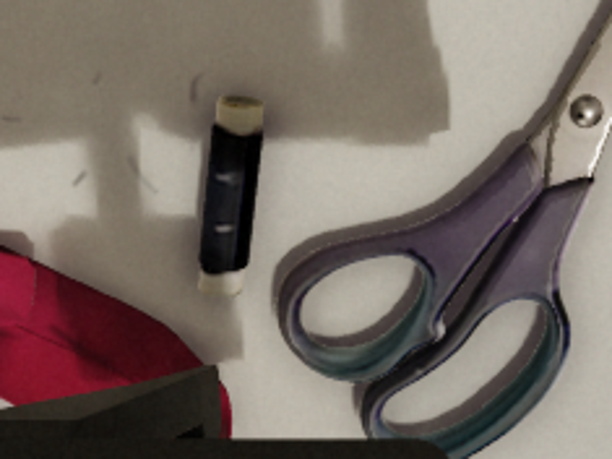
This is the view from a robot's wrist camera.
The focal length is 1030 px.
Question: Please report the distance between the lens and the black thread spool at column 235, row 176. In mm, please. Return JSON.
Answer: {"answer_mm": 313}

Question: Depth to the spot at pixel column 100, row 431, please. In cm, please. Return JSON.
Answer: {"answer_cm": 15.8}

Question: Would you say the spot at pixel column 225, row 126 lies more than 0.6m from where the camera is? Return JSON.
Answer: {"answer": false}

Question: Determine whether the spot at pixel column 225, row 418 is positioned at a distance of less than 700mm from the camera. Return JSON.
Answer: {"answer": true}

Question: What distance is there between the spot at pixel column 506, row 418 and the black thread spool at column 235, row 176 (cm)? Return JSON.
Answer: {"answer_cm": 11.5}

